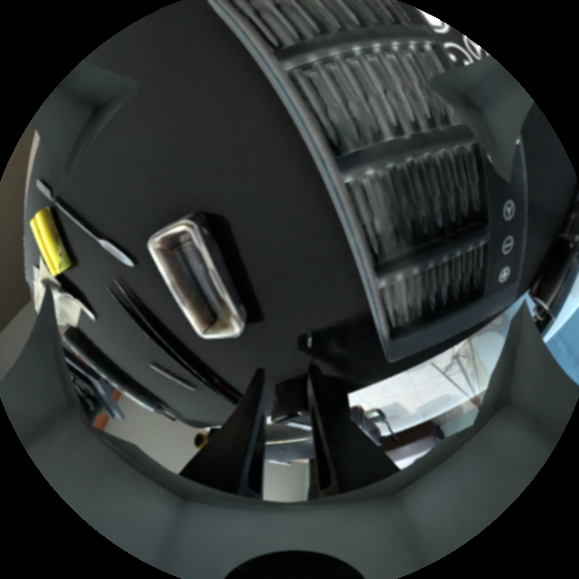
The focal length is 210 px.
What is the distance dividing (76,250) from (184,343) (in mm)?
110

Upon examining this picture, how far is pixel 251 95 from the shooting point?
5.7cm

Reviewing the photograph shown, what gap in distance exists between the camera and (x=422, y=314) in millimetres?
88

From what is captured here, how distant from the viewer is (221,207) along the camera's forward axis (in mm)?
84

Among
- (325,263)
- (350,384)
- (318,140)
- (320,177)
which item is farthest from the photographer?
(350,384)

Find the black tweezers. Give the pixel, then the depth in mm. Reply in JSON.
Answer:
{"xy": [155, 330], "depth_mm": 121}

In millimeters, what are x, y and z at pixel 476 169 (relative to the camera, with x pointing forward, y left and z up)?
(46, -66, 43)

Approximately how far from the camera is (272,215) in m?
0.086

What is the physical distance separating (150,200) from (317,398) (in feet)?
0.376

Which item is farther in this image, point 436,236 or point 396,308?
point 396,308

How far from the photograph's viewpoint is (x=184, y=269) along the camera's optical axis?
3.89 inches

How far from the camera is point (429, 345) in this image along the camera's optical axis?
9.2 cm

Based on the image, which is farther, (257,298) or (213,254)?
(257,298)

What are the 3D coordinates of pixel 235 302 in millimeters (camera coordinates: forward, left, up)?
(102, 26, -6)

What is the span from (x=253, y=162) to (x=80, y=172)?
0.361 feet

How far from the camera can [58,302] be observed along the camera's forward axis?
0.116 meters

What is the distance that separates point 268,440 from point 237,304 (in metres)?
0.176

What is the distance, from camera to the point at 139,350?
0.486 ft

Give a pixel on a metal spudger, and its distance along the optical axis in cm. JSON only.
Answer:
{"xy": [117, 252], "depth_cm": 9.3}
